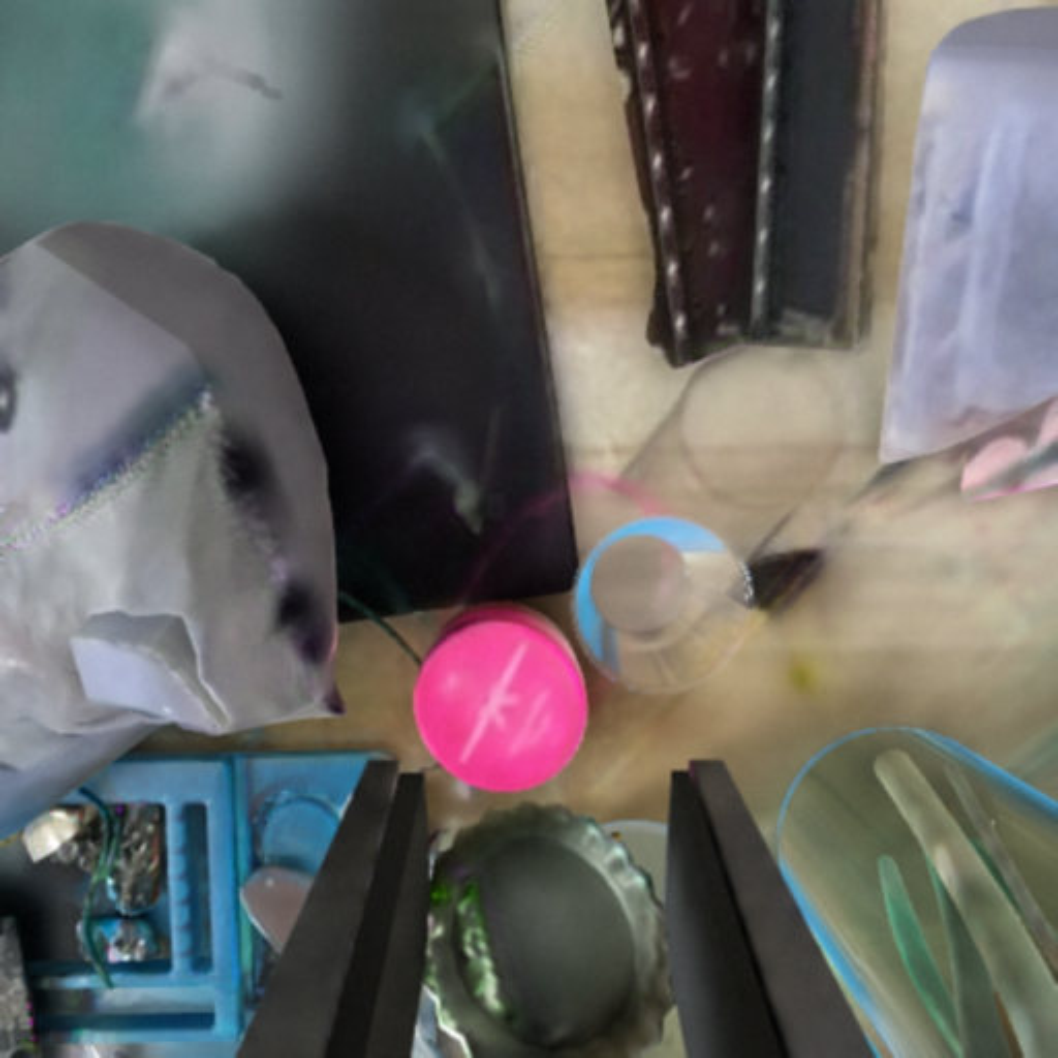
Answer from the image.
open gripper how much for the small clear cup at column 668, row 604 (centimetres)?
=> 4.5 centimetres
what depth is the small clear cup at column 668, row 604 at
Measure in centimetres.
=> 22.5 centimetres
